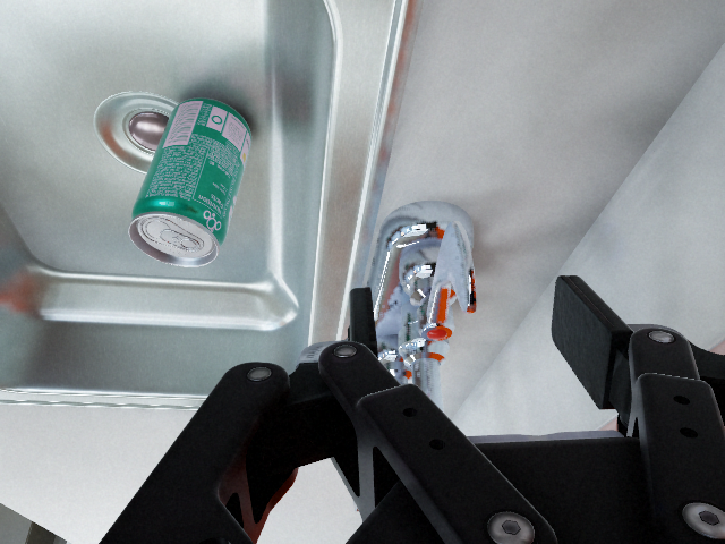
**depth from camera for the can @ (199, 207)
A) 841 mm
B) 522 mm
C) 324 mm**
C

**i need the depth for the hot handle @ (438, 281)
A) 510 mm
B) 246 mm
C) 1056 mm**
B

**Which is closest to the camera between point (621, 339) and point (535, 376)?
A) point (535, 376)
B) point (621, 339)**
B

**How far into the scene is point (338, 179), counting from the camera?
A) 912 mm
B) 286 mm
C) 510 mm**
B

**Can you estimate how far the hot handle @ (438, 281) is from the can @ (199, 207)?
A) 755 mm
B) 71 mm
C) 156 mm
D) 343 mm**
C

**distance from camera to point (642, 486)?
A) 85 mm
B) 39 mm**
A

